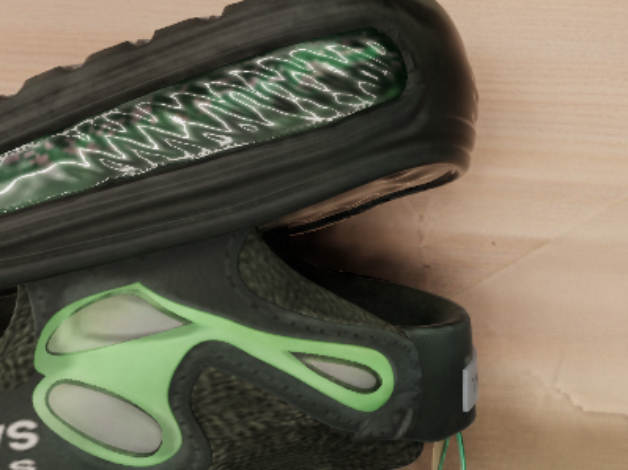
The spot at column 107, row 271 and the black sandal at column 158, row 367: distance (centimetres)?
1.7cm.
what is distance of the black sandal at column 158, row 367 to the camera
a: 5.4cm
b: 8.8cm
b
Checking: how far is the spot at column 107, row 271 from my camera right now?
a: 5.5cm
b: 8.9cm
b
What's the additional depth of the spot at column 480, row 335 compared with the spot at column 33, row 249?
a: 5.3cm
b: 31.1cm
c: 9.6cm
d: 17.3cm
a
How far off is the spot at column 594, row 385 from whoever took this picture?
a: 6.4cm
b: 13.1cm
c: 54.7cm
d: 26.8cm
b
How far is the spot at column 342, row 205 from where the picture was taken?
a: 12.3cm
b: 18.2cm
a
At what distance from the camera does the spot at column 450, row 467 appear?
a: 2.9cm
b: 6.3cm
c: 13.9cm
c
